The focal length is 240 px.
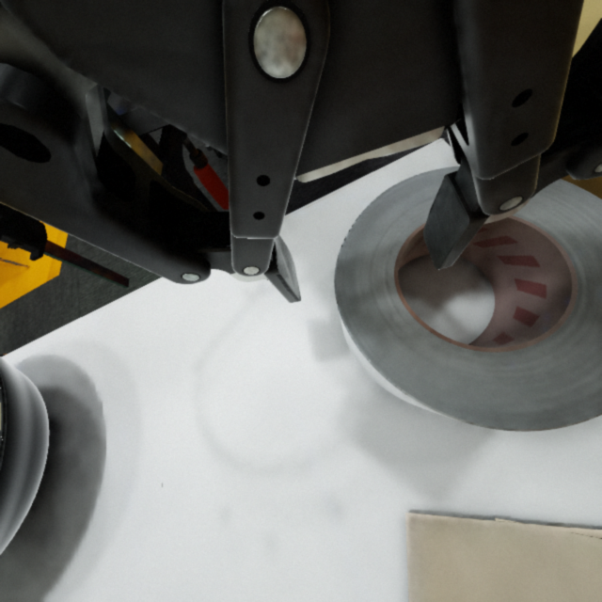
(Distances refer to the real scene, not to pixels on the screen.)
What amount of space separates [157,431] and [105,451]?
49 mm

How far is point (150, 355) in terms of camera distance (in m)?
0.21

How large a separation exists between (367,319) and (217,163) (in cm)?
150.5

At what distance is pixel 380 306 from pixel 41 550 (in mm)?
309

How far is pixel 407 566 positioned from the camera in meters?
0.13

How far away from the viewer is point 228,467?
170 mm

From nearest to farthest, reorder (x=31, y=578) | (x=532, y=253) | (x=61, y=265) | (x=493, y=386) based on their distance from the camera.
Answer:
(x=493, y=386) < (x=532, y=253) < (x=31, y=578) < (x=61, y=265)

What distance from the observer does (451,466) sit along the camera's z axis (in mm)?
142

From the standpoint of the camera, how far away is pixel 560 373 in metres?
0.10

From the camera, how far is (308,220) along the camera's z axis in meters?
0.22

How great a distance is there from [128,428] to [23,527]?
4.36 inches

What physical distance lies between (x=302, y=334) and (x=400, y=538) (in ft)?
0.44

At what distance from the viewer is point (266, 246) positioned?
0.223 feet

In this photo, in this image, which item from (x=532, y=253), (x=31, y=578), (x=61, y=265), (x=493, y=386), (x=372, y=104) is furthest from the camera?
(x=61, y=265)

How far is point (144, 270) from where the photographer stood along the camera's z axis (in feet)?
3.94

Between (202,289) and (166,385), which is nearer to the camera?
(166,385)

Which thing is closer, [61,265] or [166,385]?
[166,385]

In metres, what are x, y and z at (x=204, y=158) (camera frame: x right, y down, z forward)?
(-0.121, -0.178, 0.299)

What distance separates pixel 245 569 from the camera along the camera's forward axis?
0.15 metres

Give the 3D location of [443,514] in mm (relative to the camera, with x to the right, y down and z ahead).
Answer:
(81, 122, 136)

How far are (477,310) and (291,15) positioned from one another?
0.19 m

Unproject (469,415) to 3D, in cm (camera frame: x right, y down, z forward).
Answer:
(7.5, 5.1, 10.6)

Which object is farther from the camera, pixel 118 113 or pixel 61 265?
pixel 61 265
